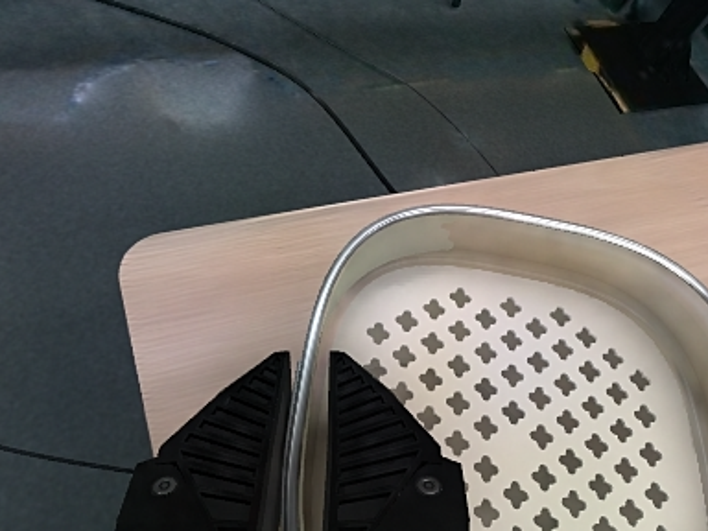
Could you estimate how far the beige strainer bucket at 391,242 is from the camera, in inches? Answer in a sentence.
The beige strainer bucket at 391,242 sits about 7.7 inches away.
How far back from the lens is the spot at 295,391, in inches? Answer in a sentence.
The spot at 295,391 sits about 6.1 inches away.
What depth would a depth sensor at the camera report for the spot at 620,275, in inches? Answer in a sentence.
It's roughly 8.3 inches from the lens.
Compute the norm of the vector from the spot at 620,275 to the beige strainer bucket at 391,242. I need it in inches. Tell me briefly.
Around 3.3 inches.
Not the pixel distance, the real one: how far is the spot at 295,391 from the spot at 559,509, in inches? Answer in a sentence.
The distance is about 3.5 inches.
What's the spatial distance between the spot at 701,458 and the spot at 373,485, in inches? Tell me briefly.
About 5.2 inches, straight-line.
